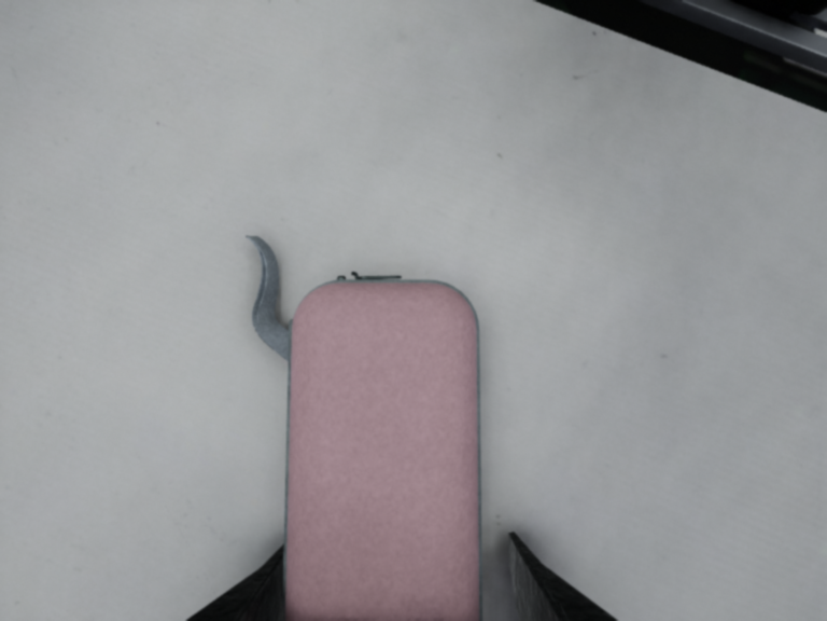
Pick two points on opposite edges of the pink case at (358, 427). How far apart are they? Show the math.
Real size ≈ 6.7 cm
Edge pixels: (286, 428), (480, 426)
Size in pixels = √((480 − 286)² + (428 − 426)²) = 194 px
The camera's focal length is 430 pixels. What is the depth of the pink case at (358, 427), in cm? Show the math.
Depth = focal length × real size ÷ size in pixels = 430 × 6.7 ÷ 194 = 14.9 cm
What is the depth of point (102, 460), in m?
0.20
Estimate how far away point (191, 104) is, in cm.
21.2
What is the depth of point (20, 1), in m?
0.22
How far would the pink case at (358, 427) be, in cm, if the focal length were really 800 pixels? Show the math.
Depth = focal length × real size ÷ size in pixels = 800 × 6.7 ÷ 194 = 27.6 cm
